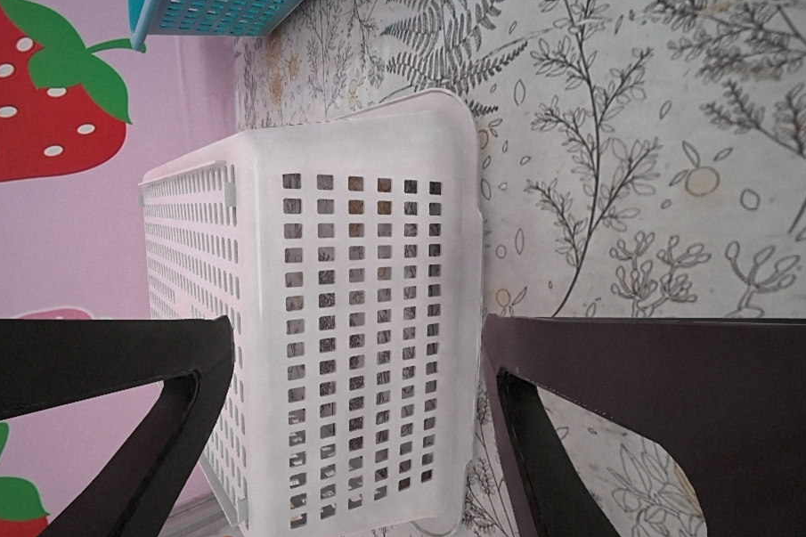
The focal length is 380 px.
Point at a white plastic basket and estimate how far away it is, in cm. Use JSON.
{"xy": [211, 272], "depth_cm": 19.8}
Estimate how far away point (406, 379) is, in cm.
19.3
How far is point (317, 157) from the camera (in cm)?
16.1
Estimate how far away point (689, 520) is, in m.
0.13
